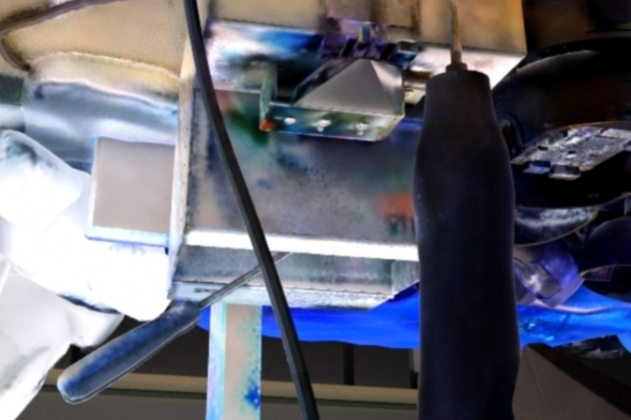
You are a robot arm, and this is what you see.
how much do we shift the wrist sideways to center the fingers on the black cable
[cm]
Right 1.8 cm.
hey which is nearer the gripper tips, the point at <357, 241> or the point at <5, 95>?
(1) the point at <357, 241> (2) the point at <5, 95>
1
By how much should the gripper move forward to bring its tips level with the black cable?
(1) 75.0 cm (2) 8.4 cm (3) 17.4 cm (4) 36.1 cm
2
